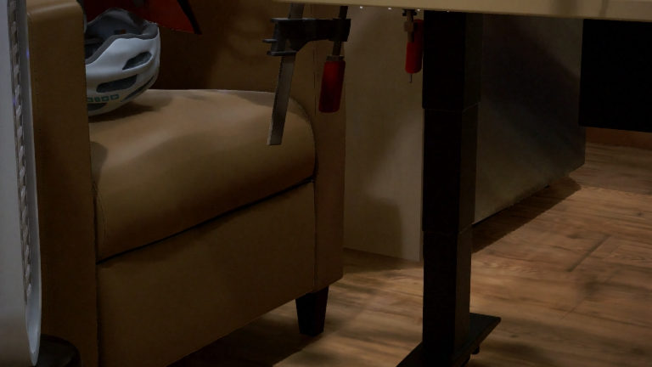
### Need depth of the spot at x=107, y=263 from the camera. Roughly is fine.
Approx. 6 feet

### How far does the camera sit from the spot at x=434, y=347? Roughly is fine.
Approx. 7 feet

### Tell me how far into the scene the spot at x=153, y=138 sits, measured from the camera. Roughly is fine.
Approx. 6 feet

### From the camera, how far is the spot at x=101, y=361? Roughly is fine.
Approx. 6 feet

### ok so the spot at x=66, y=220 and the spot at x=253, y=199, which one is further away from the camera in this shot
The spot at x=253, y=199

### Quick one: depth of the spot at x=92, y=204? Roughly is fine.
Approx. 6 feet

